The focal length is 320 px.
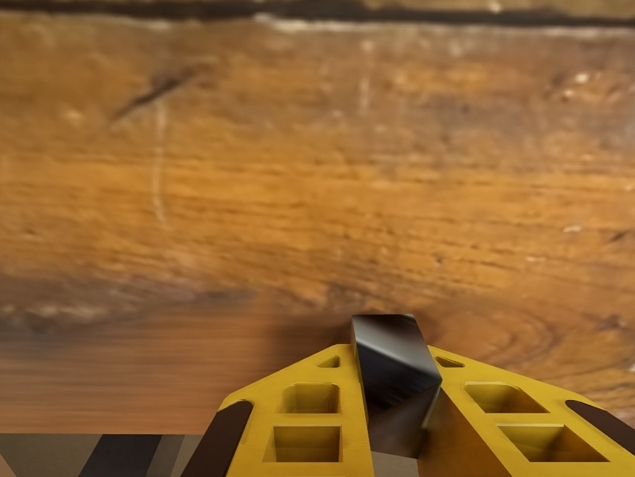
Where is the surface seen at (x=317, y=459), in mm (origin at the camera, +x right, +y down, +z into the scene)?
(0, 38, 56)

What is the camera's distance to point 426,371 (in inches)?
2.49

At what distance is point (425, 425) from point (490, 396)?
0.014 meters

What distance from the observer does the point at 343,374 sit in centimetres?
6.8

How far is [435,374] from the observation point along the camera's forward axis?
0.062m

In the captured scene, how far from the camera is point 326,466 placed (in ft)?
0.143

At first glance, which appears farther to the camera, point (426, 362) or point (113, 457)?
point (113, 457)

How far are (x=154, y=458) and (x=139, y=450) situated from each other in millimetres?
12

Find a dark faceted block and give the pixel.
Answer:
(400, 423)

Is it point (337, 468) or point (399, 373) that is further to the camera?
point (399, 373)

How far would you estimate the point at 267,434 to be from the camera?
0.050 meters

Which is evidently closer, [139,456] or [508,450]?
[508,450]

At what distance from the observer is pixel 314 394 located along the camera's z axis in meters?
0.066

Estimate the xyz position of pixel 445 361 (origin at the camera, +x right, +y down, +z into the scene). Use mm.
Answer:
(30, 29, 76)

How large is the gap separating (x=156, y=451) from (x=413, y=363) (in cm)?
23.5

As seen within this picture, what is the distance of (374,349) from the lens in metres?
0.071

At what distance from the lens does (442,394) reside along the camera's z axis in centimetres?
6.2
